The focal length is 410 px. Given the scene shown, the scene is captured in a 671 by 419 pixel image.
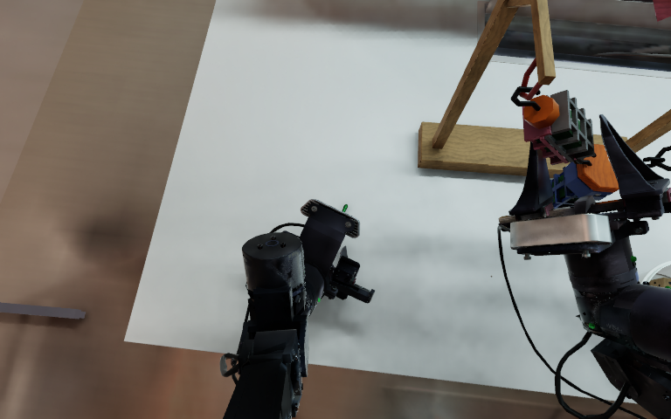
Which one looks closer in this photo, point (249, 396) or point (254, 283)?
point (249, 396)

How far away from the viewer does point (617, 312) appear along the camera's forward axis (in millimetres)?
361

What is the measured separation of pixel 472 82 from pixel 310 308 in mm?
327

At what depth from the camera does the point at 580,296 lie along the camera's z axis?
396mm

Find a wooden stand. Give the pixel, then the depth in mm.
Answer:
(494, 147), 644 mm

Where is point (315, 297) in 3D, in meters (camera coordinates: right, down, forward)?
(-0.023, 0.103, 0.474)

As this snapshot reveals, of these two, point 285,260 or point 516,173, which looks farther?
point 516,173

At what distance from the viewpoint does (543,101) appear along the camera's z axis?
351 millimetres

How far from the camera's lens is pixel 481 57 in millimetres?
442

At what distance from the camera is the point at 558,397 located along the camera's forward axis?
40.8 centimetres

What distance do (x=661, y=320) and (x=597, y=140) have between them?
41.3 cm

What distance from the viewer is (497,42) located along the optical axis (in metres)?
0.420

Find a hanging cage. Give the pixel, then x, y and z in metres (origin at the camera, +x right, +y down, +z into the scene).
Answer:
(536, 113), at (0.175, -0.083, 0.352)

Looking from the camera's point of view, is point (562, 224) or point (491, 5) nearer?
point (562, 224)

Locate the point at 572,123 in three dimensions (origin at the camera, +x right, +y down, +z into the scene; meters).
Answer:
(0.204, -0.074, 0.348)

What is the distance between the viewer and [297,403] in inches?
14.08

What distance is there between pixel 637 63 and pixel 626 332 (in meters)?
0.610

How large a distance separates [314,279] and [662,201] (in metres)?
0.346

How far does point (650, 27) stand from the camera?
758mm
